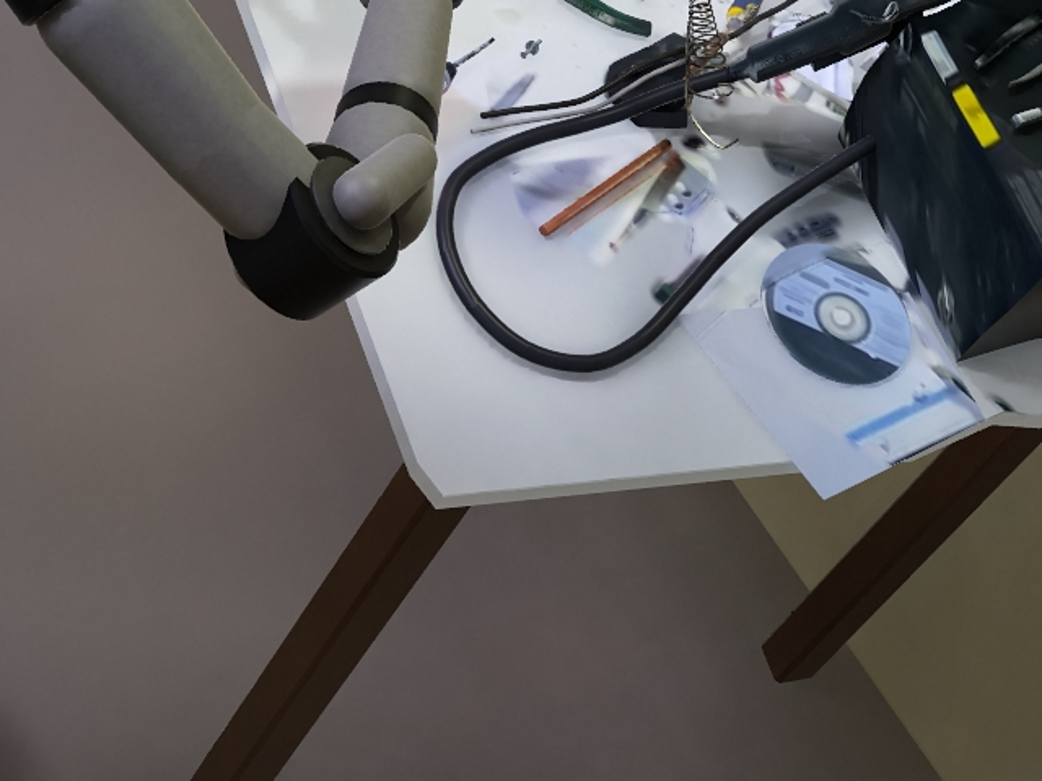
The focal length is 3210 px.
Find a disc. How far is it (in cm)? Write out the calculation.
Location: (863, 324)
Edge pixels: (776, 255), (893, 372)
Span in the image = √((893 - 776)² + (372 - 255)²) = 165 px
True span ≈ 12.1 cm
Distance from the camera = focal length × true span / span in the image = 3210 × 12.1 / 165 = 235.4 cm
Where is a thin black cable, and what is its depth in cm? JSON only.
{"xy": [573, 103], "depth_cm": 235.6}
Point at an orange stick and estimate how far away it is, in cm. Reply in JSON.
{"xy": [562, 220], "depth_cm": 229.0}
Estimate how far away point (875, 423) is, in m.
2.31
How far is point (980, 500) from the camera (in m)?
2.82
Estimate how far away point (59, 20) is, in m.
1.78
